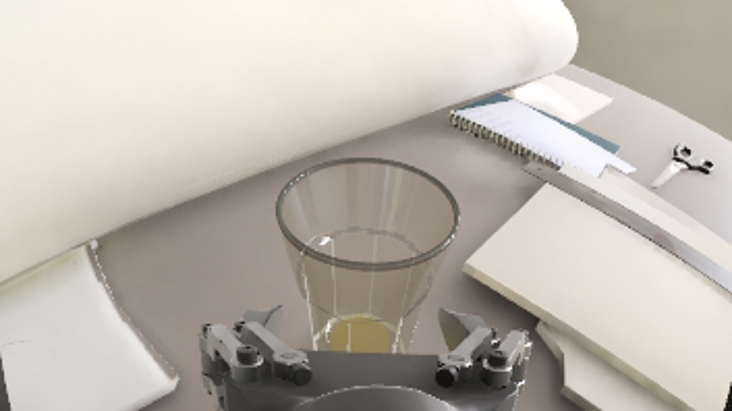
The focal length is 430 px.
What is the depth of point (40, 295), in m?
0.29
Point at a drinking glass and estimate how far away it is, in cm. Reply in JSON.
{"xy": [376, 223], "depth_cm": 25.2}
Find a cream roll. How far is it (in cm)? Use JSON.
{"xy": [224, 77], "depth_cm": 28.2}
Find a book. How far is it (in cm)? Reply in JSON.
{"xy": [480, 131], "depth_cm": 50.6}
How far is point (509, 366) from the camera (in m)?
0.12
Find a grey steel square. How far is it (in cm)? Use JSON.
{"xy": [716, 275], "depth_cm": 31.1}
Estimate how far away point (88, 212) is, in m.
0.28
